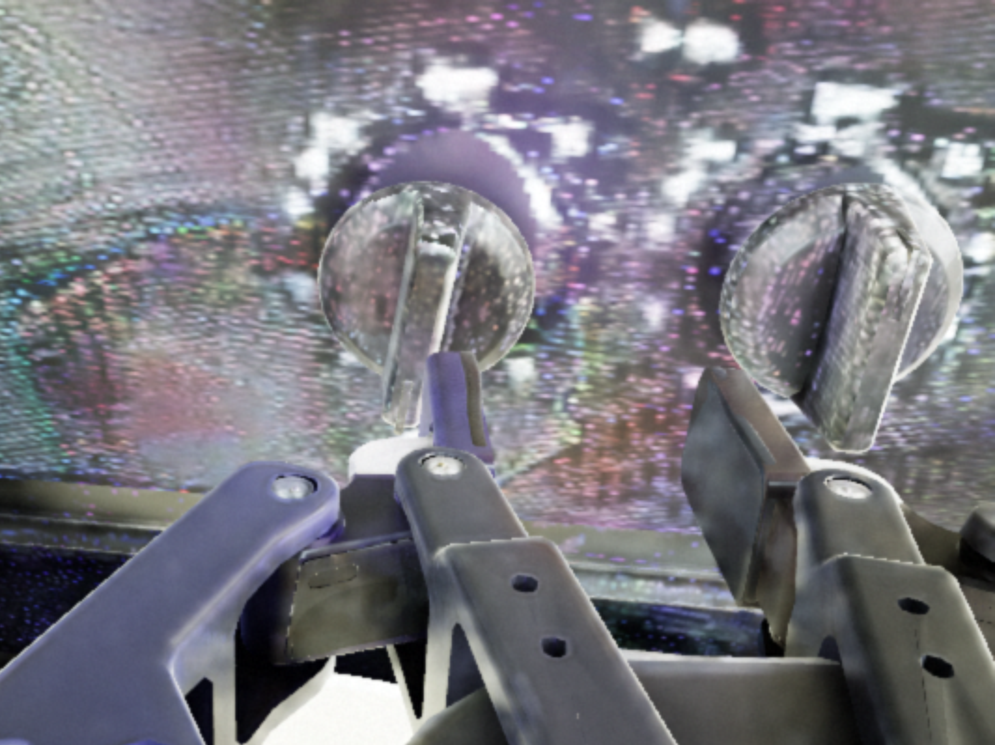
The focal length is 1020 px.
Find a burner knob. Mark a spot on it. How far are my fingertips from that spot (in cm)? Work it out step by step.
Where the fingertips would meet: at (576, 410), depth ≈ 17.1 cm
Burner knob: at (844, 269), depth ≈ 17.8 cm
Forward = object depth − fingertip depth = 17.8 − 17.1 = 0.7 cm
Right of the fingertips ≈ 4.8 cm
Down from the fingertips ≈ -2.4 cm
Straight-line distance = √(forward² + right² + down²) = √(0.7² + 4.8² + (-2.4)²) = 5.4 cm
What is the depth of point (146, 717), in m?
0.083
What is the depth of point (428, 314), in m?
0.182
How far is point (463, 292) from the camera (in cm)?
19.6
